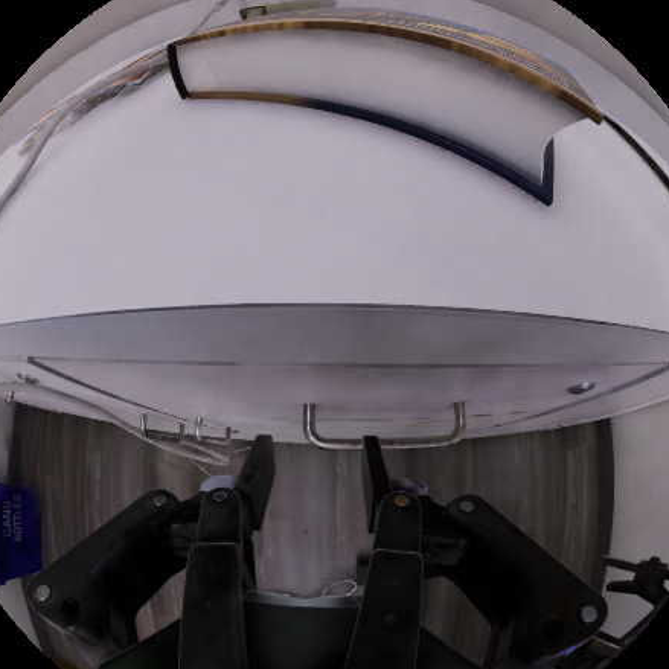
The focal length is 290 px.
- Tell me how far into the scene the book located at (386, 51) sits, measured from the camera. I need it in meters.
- Roughly 0.061 m.
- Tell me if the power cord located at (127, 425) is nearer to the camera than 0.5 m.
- Yes
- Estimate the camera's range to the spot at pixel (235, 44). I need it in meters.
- 0.076 m from the camera.
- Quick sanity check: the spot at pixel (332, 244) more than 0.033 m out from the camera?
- Yes
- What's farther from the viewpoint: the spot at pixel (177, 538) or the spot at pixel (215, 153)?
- Probably the spot at pixel (215, 153).
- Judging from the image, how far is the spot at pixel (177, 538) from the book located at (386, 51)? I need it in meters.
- About 0.167 m, straight-line.
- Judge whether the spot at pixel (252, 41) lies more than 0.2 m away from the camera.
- No
